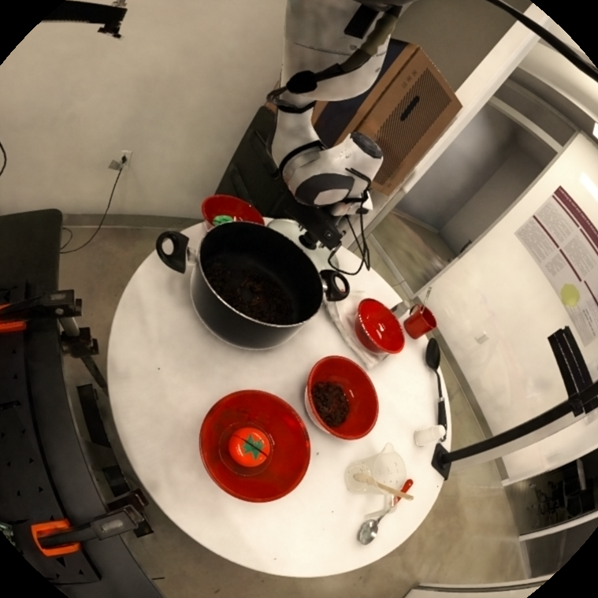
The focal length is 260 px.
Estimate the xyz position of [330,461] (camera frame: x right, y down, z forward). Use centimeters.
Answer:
(5.6, 28.9, 39.9)

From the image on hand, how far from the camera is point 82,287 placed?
3.174ft

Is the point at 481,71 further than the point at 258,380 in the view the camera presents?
Yes

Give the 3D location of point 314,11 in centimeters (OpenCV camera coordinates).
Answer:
(1.3, -23.7, 11.9)

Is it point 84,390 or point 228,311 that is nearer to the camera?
point 228,311

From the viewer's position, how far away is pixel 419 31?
0.672 metres

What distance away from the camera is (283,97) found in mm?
305

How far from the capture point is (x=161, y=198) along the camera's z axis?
50.52 inches

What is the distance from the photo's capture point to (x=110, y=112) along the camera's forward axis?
74.0 cm

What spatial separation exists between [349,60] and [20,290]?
378mm

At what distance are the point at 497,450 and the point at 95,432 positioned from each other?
143.6 centimetres

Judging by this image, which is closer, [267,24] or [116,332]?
[116,332]

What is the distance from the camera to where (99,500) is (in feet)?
0.406

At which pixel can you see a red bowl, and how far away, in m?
(391, 343), 0.653 m

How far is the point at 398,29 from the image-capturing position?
752mm

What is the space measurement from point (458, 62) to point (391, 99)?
0.571 meters

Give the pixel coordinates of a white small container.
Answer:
[433,431]

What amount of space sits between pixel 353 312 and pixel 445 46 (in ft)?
4.063

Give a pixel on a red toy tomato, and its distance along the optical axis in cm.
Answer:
[240,447], 30.5 cm

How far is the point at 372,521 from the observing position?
1.133 ft

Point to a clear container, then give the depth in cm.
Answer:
[384,463], 39.5 cm

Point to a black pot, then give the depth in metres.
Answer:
(294,273), 0.575 metres
